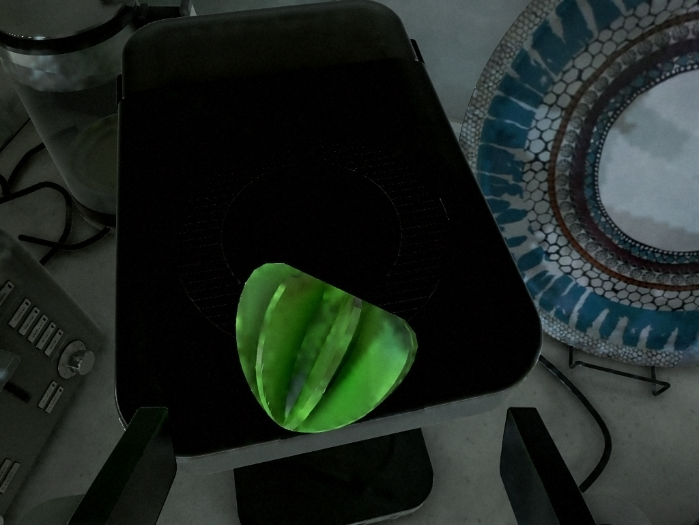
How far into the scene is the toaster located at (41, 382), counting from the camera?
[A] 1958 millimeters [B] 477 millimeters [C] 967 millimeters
B
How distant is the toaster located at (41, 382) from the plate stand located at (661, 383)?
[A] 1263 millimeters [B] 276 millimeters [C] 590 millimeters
C
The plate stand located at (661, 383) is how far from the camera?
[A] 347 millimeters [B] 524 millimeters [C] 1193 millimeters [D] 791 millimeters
B
